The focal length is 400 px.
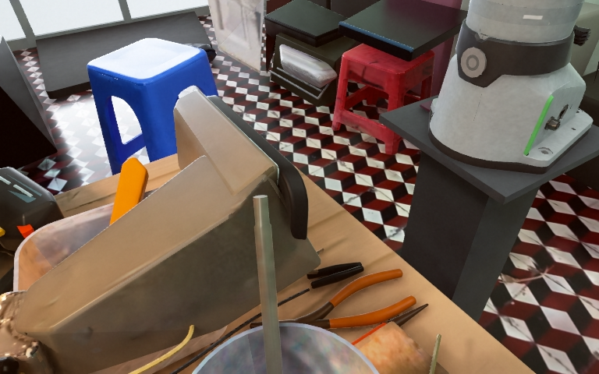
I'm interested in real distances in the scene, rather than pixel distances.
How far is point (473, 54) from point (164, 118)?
3.060 ft

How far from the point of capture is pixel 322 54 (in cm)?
172.5

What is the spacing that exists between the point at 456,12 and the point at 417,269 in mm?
1162

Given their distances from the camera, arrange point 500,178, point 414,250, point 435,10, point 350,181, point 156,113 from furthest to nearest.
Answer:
point 435,10
point 350,181
point 156,113
point 414,250
point 500,178

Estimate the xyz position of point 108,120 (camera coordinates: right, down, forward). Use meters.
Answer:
(-0.606, -0.211, 1.271)

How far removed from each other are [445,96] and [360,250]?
0.818 ft

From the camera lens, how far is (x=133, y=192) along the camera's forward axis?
346 millimetres

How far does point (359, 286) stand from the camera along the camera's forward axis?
1.199 ft

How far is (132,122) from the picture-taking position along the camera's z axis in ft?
5.873

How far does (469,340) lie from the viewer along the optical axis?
0.331 meters

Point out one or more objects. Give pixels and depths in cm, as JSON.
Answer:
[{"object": "blue plastic stool", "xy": [163, 65], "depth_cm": 117.6}, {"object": "pliers", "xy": [318, 319], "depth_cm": 34.1}, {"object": "flat black slab", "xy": [391, 22], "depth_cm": 144.4}]

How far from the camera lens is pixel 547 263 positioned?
1120 millimetres

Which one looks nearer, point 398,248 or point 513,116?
point 513,116

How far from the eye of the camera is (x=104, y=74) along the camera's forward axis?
116.2cm

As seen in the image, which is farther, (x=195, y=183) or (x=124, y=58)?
(x=124, y=58)

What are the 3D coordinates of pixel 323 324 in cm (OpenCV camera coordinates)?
(2.0, 11.5, 33.6)

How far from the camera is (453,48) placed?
64.65 inches

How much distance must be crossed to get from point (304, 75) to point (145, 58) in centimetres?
66.3
